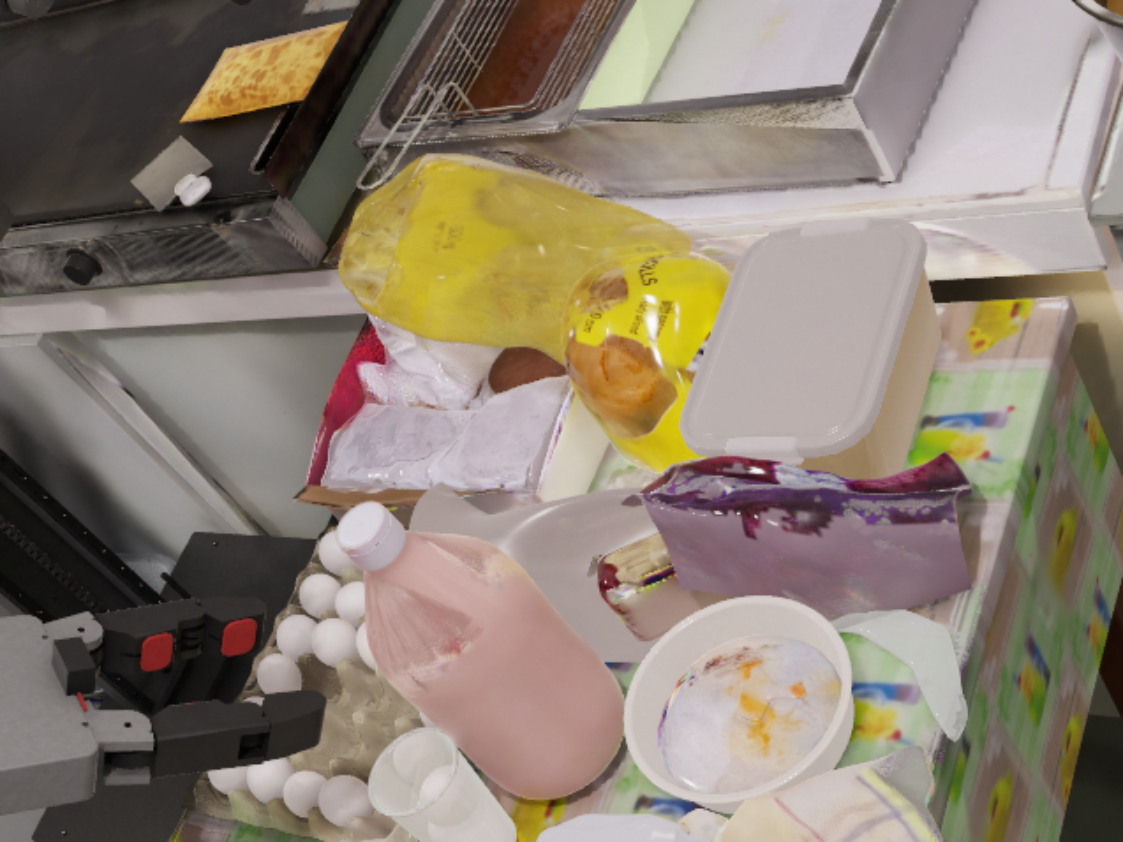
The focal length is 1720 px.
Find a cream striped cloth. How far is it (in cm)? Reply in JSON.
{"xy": [873, 819], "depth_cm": 120.2}
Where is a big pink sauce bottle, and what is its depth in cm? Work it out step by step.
Position in the image: (533, 738)
Opposite edges: (432, 720), (551, 606)
Size in pixels = √((551 − 432)² + (720 − 606)²) = 165 px
Real size ≈ 12.7 cm
Depth = focal length × real size / size in pixels = 1720 × 12.7 / 165 = 132.4 cm
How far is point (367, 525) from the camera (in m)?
1.236
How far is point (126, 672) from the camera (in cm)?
138.5
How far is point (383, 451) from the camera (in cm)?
167.4
